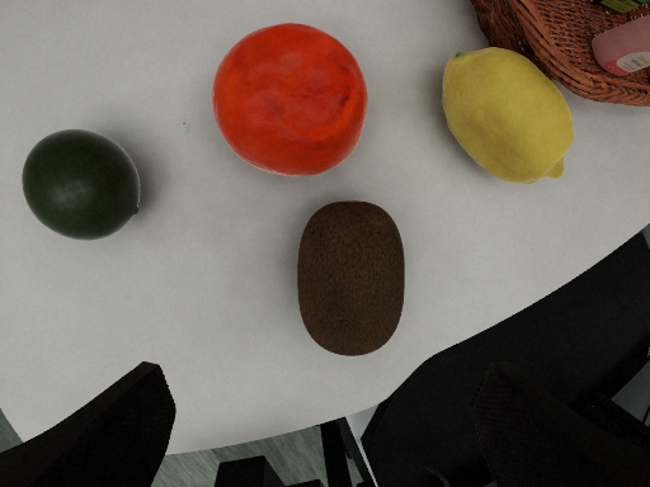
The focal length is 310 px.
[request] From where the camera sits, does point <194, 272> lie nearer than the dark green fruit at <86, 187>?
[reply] No.
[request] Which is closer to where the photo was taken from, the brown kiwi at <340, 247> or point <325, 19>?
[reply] The brown kiwi at <340, 247>.
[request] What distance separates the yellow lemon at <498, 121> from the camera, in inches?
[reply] About 4.9in.
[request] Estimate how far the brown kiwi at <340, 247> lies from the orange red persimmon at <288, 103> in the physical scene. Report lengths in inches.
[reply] About 2.4in.
